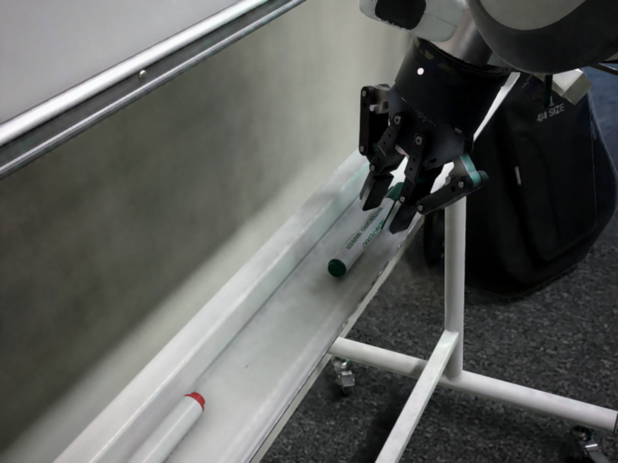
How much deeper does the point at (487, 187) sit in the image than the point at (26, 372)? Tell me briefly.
Something like 0.7 meters.
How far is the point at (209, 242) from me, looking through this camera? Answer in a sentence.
The point at (209, 242) sits about 1.0 meters away.
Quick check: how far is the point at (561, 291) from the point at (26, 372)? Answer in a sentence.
The distance is about 1.2 meters.
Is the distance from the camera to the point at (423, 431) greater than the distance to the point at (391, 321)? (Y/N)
N
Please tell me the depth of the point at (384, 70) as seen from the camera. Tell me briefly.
Approximately 1.5 meters.
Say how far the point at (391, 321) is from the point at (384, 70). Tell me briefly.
About 0.5 meters.
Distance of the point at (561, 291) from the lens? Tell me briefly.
1.6 meters or so.
